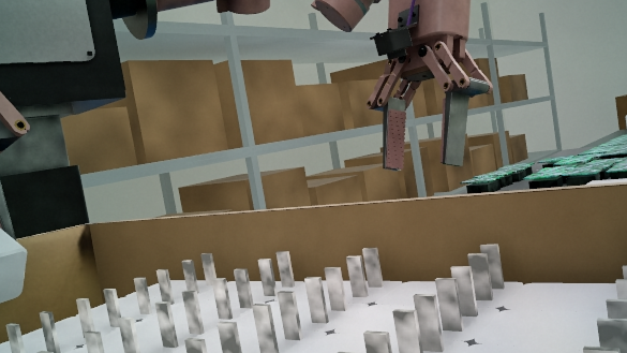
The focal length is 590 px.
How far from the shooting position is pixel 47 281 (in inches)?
13.97

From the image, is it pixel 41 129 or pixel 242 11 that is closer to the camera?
pixel 41 129

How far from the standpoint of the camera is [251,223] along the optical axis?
0.299m

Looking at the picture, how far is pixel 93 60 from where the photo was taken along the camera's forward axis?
817mm

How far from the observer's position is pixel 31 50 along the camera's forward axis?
75.9 cm

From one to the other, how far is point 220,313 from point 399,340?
97mm

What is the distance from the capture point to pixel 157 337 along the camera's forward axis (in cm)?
22.2

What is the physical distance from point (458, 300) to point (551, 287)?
0.047m

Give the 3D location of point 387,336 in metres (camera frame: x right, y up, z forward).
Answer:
(0.017, -0.038, 0.139)

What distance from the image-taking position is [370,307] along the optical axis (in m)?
0.213

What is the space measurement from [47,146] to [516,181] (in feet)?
2.163

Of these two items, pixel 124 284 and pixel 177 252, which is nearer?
pixel 177 252

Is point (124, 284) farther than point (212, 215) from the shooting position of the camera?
Yes

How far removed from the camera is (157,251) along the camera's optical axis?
0.343 m

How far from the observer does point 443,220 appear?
0.238 meters

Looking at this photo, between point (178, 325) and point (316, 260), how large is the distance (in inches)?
2.84

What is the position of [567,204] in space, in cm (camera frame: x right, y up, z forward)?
(9.1, -1.0, 20.9)
